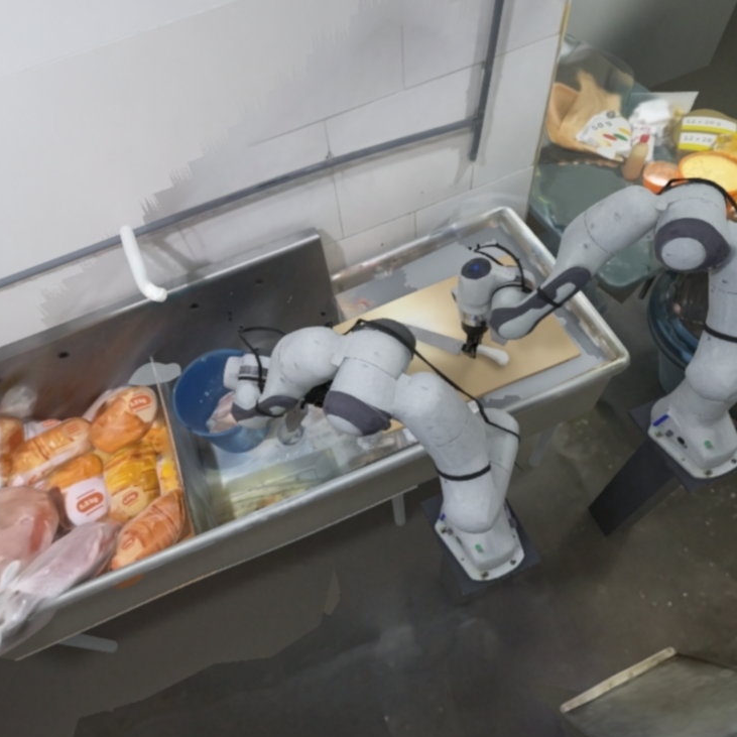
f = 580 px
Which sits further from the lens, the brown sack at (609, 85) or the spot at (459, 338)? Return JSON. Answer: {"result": "brown sack at (609, 85)"}
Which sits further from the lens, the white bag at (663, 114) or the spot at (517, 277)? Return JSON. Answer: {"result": "white bag at (663, 114)"}
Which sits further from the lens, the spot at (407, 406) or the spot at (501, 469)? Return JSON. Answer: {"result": "spot at (501, 469)"}
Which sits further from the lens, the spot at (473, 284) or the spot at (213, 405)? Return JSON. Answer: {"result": "spot at (213, 405)"}
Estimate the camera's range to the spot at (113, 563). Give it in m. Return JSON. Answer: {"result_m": 1.46}
